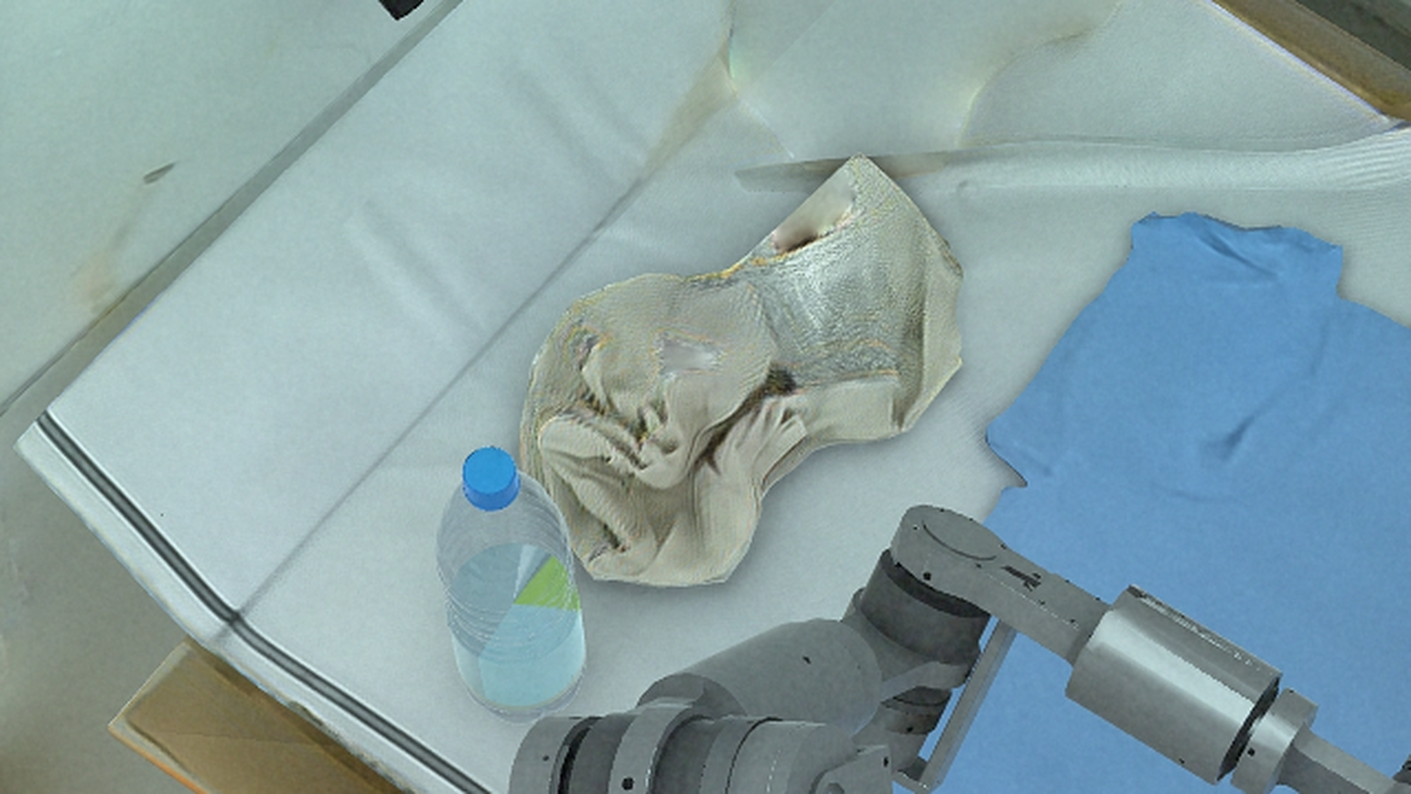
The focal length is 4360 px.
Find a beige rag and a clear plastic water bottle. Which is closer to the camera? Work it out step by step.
Beige rag: pixel (722, 367), depth ≈ 277.3 cm
Clear plastic water bottle: pixel (497, 559), depth ≈ 251.5 cm
Compare the depths: 251.5 < 277.3
Answer: clear plastic water bottle
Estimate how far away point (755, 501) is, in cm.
275.9
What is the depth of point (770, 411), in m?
2.773
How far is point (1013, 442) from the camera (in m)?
2.815
